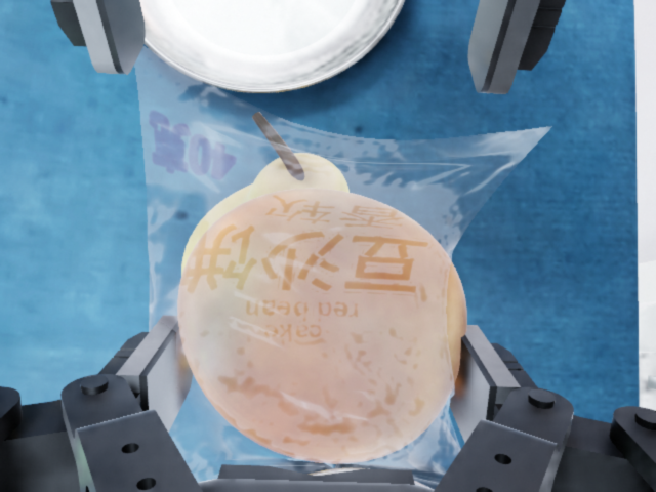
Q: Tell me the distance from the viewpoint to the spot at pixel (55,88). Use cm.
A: 24.9 cm
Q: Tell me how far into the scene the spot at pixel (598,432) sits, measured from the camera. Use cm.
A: 10.6 cm
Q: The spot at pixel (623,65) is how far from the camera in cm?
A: 25.5 cm
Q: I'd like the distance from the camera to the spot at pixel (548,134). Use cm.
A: 25.1 cm
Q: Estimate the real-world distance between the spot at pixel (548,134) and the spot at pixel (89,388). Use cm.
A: 22.3 cm
